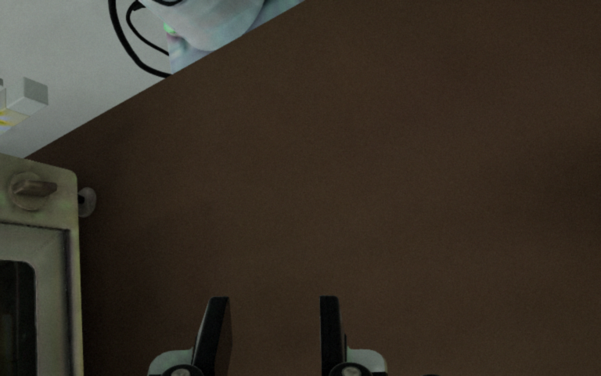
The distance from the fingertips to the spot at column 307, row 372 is 229mm.
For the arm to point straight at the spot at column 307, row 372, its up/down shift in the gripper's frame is 160mm down.
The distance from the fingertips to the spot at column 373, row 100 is 262mm.
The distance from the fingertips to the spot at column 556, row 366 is 215mm.
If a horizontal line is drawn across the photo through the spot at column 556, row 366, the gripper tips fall above it.
